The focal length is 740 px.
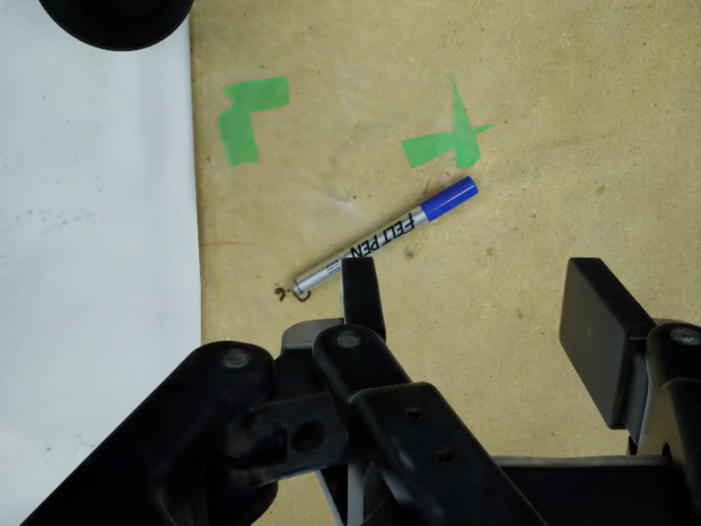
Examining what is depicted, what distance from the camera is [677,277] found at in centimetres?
68.1

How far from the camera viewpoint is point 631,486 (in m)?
0.09

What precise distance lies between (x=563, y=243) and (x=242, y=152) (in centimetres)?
28.6

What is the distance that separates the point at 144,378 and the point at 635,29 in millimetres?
470

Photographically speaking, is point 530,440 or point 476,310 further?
point 530,440

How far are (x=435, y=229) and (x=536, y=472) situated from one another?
0.51 m

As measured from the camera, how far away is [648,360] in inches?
4.90

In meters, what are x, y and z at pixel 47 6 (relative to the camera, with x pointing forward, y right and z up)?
(0.373, -0.152, 0.129)

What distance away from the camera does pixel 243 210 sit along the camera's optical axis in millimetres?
558

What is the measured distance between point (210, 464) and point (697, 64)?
0.58m

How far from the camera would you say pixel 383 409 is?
3.82 inches

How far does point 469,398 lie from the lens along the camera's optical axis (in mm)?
687

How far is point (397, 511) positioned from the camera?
3.43 inches

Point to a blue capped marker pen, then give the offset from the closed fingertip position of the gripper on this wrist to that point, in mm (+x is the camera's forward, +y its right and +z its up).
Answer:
[392,232], offset (405, 5, 30)

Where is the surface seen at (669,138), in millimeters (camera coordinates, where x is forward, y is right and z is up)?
(615, 264, 103)

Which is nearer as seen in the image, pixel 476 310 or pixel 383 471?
pixel 383 471

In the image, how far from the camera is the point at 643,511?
8.8cm
